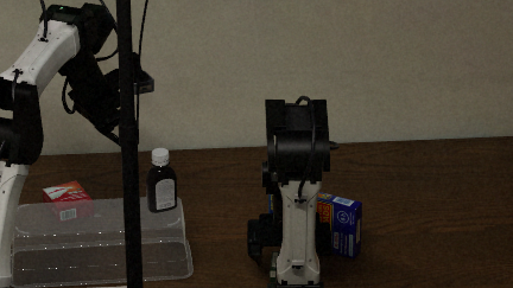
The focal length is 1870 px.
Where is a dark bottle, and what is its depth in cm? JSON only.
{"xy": [164, 202], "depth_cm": 321.2}
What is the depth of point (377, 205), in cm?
342.4
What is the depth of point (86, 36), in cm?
302.8
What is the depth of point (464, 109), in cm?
361.7
